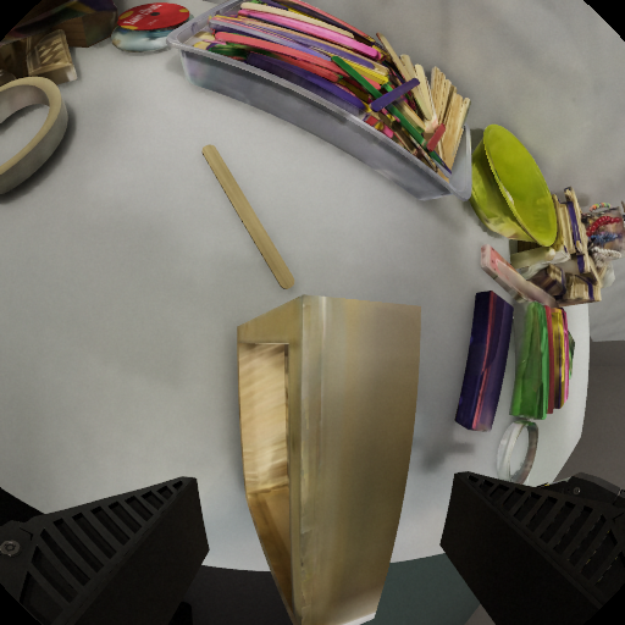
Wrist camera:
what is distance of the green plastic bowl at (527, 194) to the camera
24.7 centimetres.
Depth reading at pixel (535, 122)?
18.6 centimetres.
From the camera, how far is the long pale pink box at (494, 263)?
23.6 centimetres.
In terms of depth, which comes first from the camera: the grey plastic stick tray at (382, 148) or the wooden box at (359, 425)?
The wooden box.
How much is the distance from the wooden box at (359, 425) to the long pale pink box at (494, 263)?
25.8 centimetres.
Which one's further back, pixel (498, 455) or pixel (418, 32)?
Pixel (498, 455).
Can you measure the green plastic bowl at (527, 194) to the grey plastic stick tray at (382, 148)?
21.7 centimetres.
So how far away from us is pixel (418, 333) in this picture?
6.0 centimetres.
